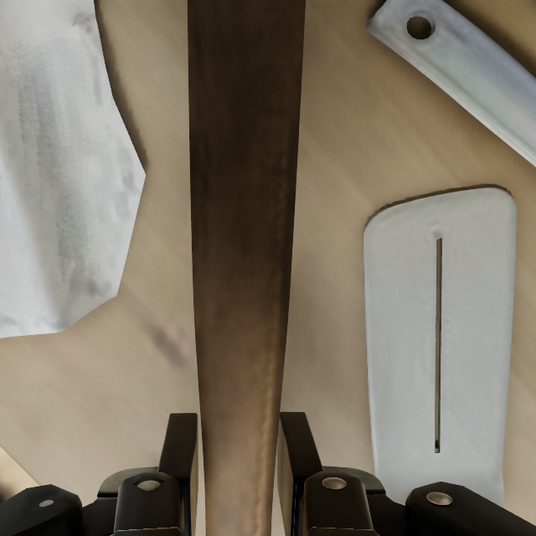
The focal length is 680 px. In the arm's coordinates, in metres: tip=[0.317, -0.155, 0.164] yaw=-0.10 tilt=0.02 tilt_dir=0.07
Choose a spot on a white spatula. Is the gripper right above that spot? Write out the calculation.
White spatula: at (472, 460)
Where the gripper would land: (226, 327)
Error right in the picture ≈ 0.110 m
Error up in the picture ≈ -0.059 m
Picture right, in the arm's axes = (cos(yaw), sin(yaw)) = (cos(-0.10), sin(-0.10)) = (0.995, -0.100)
Picture up, in the arm's axes = (-sin(yaw), cos(yaw)) = (0.100, 0.995)
Move = error right · picture right + error up · picture up = 0.110 · (0.995, -0.100) + (-0.059) · (0.100, 0.995) = (0.104, -0.070) m
Goal = tip + move = (0.317, -0.155) + (0.104, -0.070) = (0.421, -0.225) m
Distance to move = √(0.104² + (-0.070)²) = 0.125 m
Lined up (within 0.02 m)? 0.125 ≥ 0.02, so no
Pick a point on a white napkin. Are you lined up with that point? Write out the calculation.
White napkin: at (36, 141)
Where the gripper would land: (226, 327)
Error right in the picture ≈ -0.075 m
Error up in the picture ≈ 0.080 m
Picture right, in the arm's axes = (cos(yaw), sin(yaw)) = (cos(-0.10), sin(-0.10)) = (0.995, -0.100)
Picture up, in the arm's axes = (-sin(yaw), cos(yaw)) = (0.100, 0.995)
Move = error right · picture right + error up · picture up = -0.075 · (0.995, -0.100) + 0.080 · (0.100, 0.995) = (-0.067, 0.087) m
Goal = tip + move = (0.317, -0.155) + (-0.067, 0.087) = (0.250, -0.068) m
Distance to move = √((-0.067)² + 0.087²) = 0.110 m
Lined up (within 0.02 m)? 0.110 ≥ 0.02, so no
